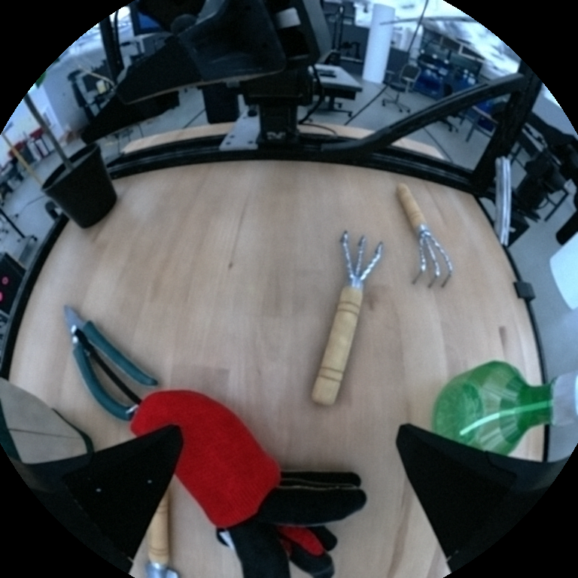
Prompt: How would you describe where the green plant located at (84,187) is, relative to the fingers, on all three gripper axes (millimetres)? Answer in JSON. Positive means left and up and forward.
Response: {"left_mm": 267, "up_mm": 185, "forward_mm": 126}

Prompt: Lining up with the spot at (500,223) — what's the left/right and up/down move for the gripper (millimetres)? Answer in JSON. Use signs: + is left and up.
Response: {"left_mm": -336, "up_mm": 156}

Prompt: Are the jaws nearer the hand rake located at (329,389) or the pruning shears located at (112,406)? Answer in JSON.
Response: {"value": "hand rake"}

